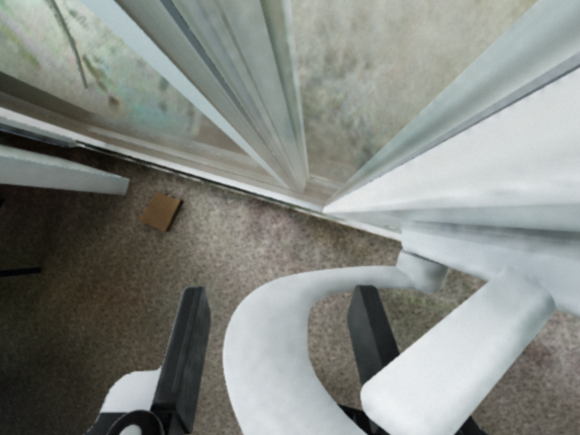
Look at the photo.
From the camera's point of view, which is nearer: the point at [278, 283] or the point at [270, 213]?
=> the point at [278, 283]
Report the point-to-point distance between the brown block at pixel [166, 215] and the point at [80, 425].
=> ~999 mm
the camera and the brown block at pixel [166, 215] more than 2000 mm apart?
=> no
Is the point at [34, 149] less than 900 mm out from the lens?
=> no
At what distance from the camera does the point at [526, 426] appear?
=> ~1031 mm
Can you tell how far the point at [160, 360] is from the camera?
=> ~1130 mm
